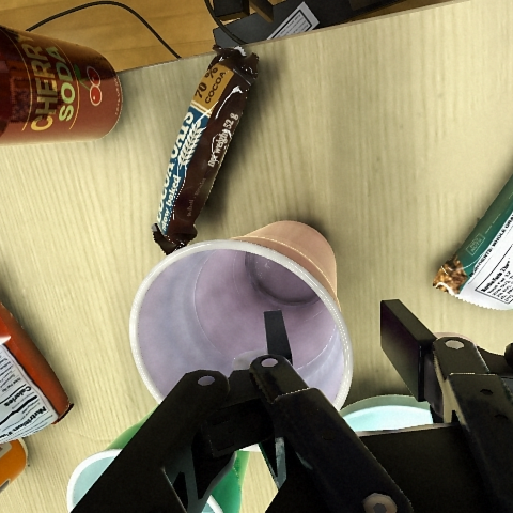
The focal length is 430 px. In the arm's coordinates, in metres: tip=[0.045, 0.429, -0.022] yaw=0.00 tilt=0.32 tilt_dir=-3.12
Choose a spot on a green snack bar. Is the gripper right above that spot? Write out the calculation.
Green snack bar: at (509, 239)
Spot straight below the gripper: (336, 307)
Offset right in the image ~ 0.081 m
Offset up in the image ~ 0.016 m
Image right, in the arm's axes = (cos(yaw), sin(yaw)) = (cos(0.00), sin(0.00)) = (1.000, 0.000)
Image up, in the arm's axes = (-sin(yaw), cos(yaw)) = (0.000, 1.000)
Move = offset right * image right + offset up * image up = 0.081 * (1.000, 0.000) + 0.016 * (0.000, 1.000) = (0.081, 0.016) m
Goal = tip + move = (0.045, 0.429) + (0.081, 0.016) = (0.126, 0.445) m
Distance to move = sqrt(0.081**2 + 0.016**2) = 0.083 m
Lined up (within 0.02 m)? 0.083 >= 0.02, so no
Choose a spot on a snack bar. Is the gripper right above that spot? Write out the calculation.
Snack bar: at (183, 203)
Spot straight below the gripper: (336, 307)
Offset right in the image ~ -0.094 m
Offset up in the image ~ 0.040 m
Image right, in the arm's axes = (cos(yaw), sin(yaw)) = (cos(0.00), sin(0.00)) = (1.000, 0.000)
Image up, in the arm's axes = (-sin(yaw), cos(yaw)) = (0.000, 1.000)
Move = offset right * image right + offset up * image up = -0.094 * (1.000, 0.000) + 0.040 * (0.000, 1.000) = (-0.094, 0.040) m
Goal = tip + move = (0.045, 0.429) + (-0.094, 0.040) = (-0.049, 0.469) m
Distance to move = sqrt((-0.094)**2 + 0.040**2) = 0.102 m
Lined up (within 0.02 m)? 0.102 >= 0.02, so no
